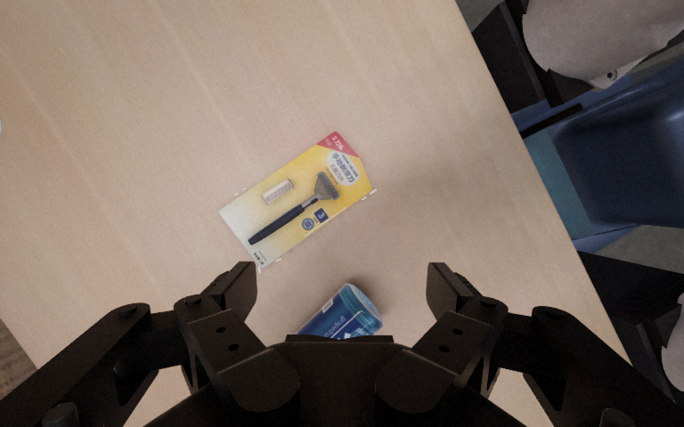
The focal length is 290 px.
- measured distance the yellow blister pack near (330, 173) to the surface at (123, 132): 25.8 cm.
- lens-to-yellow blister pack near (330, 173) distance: 37.5 cm.
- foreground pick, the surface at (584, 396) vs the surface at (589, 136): The surface at (584, 396).
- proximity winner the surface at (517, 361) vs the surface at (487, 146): The surface at (517, 361).
